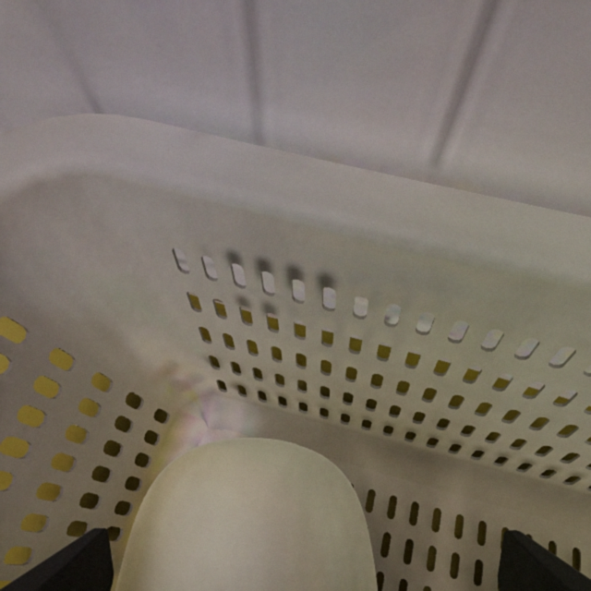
Find: distance between gripper tips and the white storage basket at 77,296. Report lengths in millimeters. Tell me briefly.
Looks like 82 mm.
Determine the left-right offset of pixel 118,311 from the fingertips. Report lengths in millimeters. Tell me briefly.
52 mm to the left or so.
In the left-right direction, how far is pixel 550,502 from the fingers in millimeters? Tell me briefly.
For pixel 550,502: 84 mm to the right.
